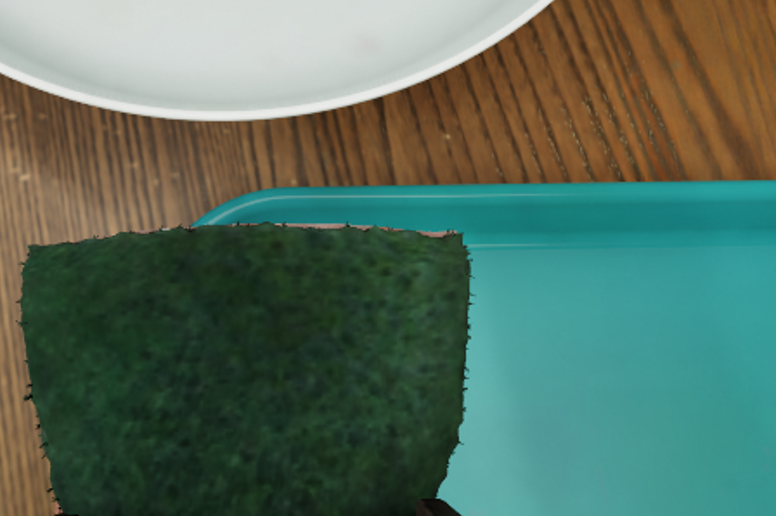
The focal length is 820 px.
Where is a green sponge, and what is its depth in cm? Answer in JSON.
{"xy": [191, 425], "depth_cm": 9.0}
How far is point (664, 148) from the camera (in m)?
0.287
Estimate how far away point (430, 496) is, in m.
0.093
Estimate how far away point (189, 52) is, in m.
0.167
